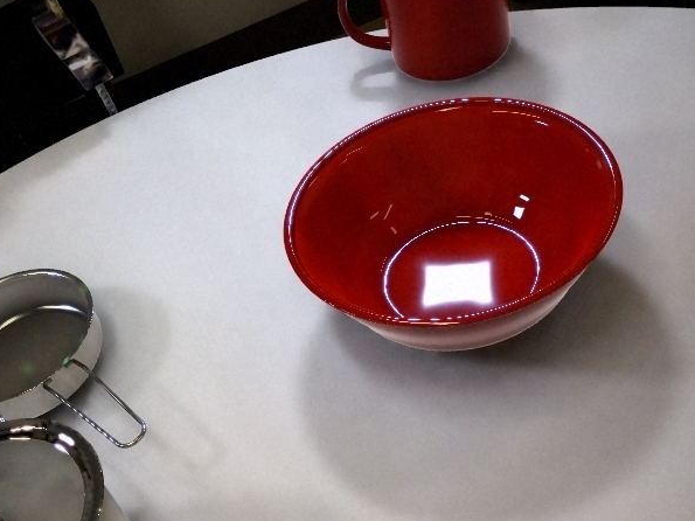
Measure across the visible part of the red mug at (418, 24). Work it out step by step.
Physical size ~ 11.0 cm
Opposite edges: (342, 24), (510, 24)
Size in pixels = 510 - 342 = 168 px
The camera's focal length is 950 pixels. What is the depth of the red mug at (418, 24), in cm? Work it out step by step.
Depth = focal length * physical size / size in pixels = 950 * 11.0 / 168 = 62.2 cm
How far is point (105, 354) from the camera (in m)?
0.527
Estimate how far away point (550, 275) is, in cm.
47.4
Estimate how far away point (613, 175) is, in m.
0.442
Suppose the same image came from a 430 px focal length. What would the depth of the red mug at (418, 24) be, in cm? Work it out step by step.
Depth = focal length * physical size / size in pixels = 430 * 11.0 / 168 = 28.2 cm
